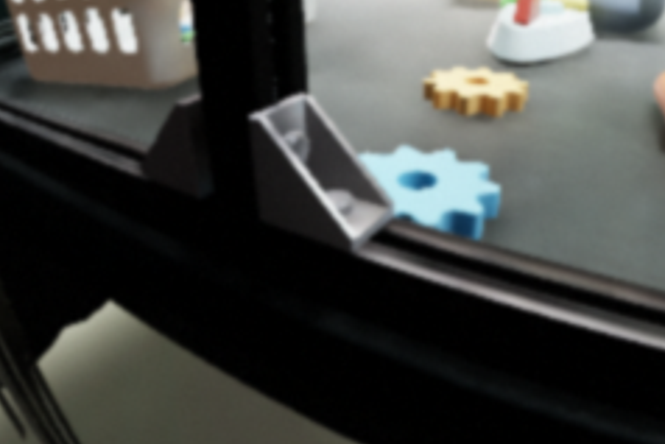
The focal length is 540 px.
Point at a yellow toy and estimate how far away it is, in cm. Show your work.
Location: (451, 90)
Edges: (424, 87), (527, 96)
Size in pixels = √((527 - 424)² + (96 - 87)²) = 103 px
Real size ≈ 5.2 cm
Distance = focal length × real size / size in pixels = 540 × 5.2 / 103 = 27.3 cm
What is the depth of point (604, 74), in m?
0.325
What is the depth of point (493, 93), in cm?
25.2
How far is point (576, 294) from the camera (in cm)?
11.0
